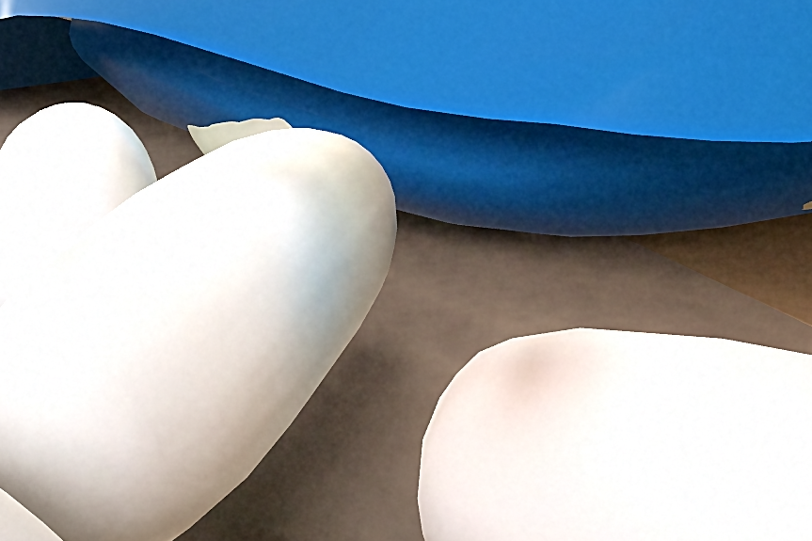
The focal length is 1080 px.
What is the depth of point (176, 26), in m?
0.320
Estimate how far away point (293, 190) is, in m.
0.205
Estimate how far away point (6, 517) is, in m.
0.114
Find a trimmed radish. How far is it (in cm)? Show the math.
Location: (236, 247)
Edges: (77, 236), (296, 416)
Apparent size = sqrt((296 - 77)^2 + (416 - 236)^2) = 283 px
Physical size: about 4.7 cm
Depth = focal length * physical size / apparent size = 1080 * 4.7 / 283 = 17.9 cm
